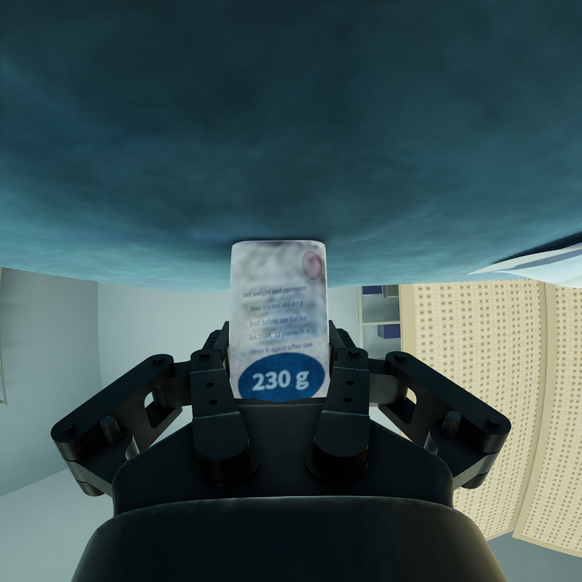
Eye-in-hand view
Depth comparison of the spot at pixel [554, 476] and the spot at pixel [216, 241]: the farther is the spot at pixel [554, 476].
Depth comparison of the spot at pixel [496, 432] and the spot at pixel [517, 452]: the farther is the spot at pixel [517, 452].
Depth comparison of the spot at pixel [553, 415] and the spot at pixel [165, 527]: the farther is the spot at pixel [553, 415].
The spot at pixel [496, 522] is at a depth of 63 cm.
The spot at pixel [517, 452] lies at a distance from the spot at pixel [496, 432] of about 101 cm.
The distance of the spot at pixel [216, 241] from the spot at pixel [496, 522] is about 126 cm.
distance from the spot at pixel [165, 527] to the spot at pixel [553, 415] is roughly 107 cm
